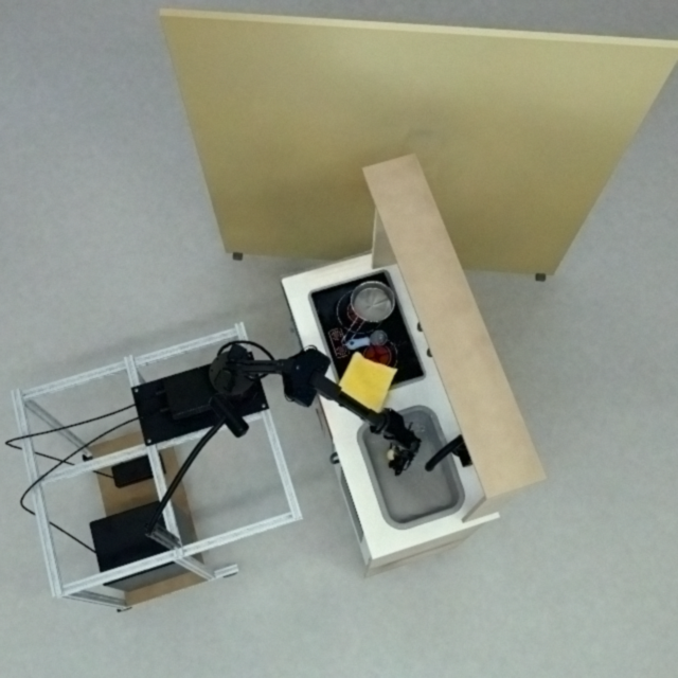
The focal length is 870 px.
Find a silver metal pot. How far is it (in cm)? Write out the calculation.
Position in the image: (374, 308)
Edge pixels: (351, 294), (371, 324)
Span in the image = sqrt((371 - 351)**2 + (324 - 294)**2) = 36 px
Physical span ~ 8.0 cm
Distance from the camera = focal length * physical span / span in the image = 870 * 8.0 / 36 = 193.3 cm
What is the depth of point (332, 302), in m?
1.979
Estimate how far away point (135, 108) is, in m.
2.954
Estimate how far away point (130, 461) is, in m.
2.421
